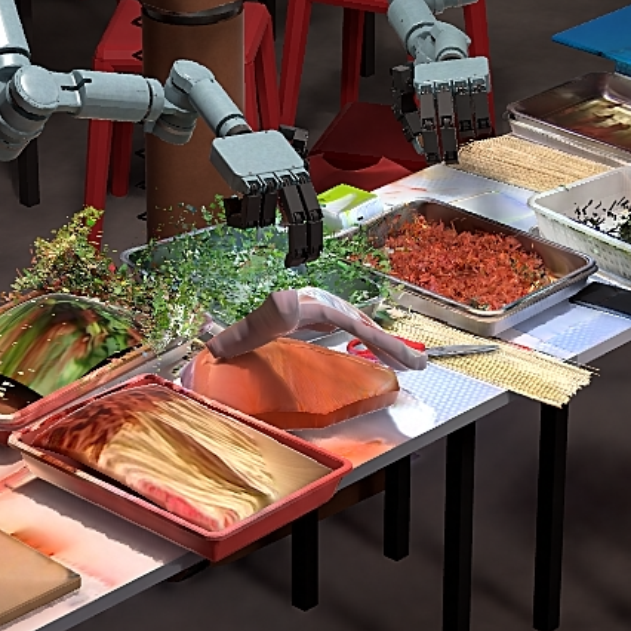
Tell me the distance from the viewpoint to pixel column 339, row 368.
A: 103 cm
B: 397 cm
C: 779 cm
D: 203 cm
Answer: B: 397 cm
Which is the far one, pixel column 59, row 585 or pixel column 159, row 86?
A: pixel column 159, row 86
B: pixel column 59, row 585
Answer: A: pixel column 159, row 86
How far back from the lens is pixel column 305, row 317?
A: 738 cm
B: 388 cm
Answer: B: 388 cm
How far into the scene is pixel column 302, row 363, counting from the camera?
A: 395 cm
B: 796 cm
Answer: A: 395 cm
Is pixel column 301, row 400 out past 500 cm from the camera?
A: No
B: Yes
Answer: A: No
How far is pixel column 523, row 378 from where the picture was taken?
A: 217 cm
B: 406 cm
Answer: B: 406 cm
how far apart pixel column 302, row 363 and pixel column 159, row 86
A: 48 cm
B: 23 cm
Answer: A: 48 cm
